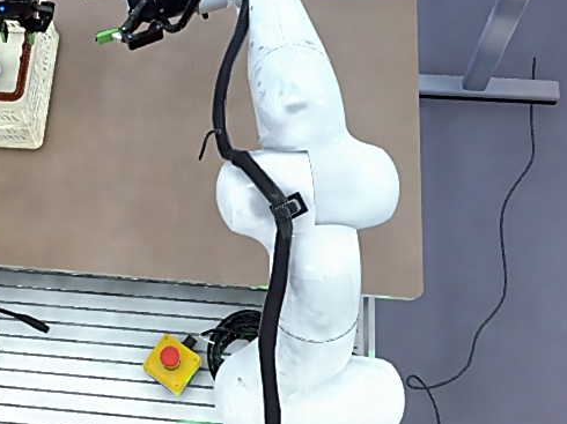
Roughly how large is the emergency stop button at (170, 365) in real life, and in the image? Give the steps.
Actual size ≈ 10.0 cm
Opposite edges: (158, 383), (192, 337)
Size in pixels = √((192 - 158)² + (383 - 337)²) = 57 px
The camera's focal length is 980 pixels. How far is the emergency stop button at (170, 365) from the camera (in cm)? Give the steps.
Distance from the camera = focal length × actual size / size in pixels = 980 × 10.0 / 57 = 171.9 cm
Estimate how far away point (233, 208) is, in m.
1.18
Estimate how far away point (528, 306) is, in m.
2.48
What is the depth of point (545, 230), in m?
2.57
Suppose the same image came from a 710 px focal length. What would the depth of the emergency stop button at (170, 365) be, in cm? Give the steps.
Distance from the camera = focal length × actual size / size in pixels = 710 × 10.0 / 57 = 124.6 cm
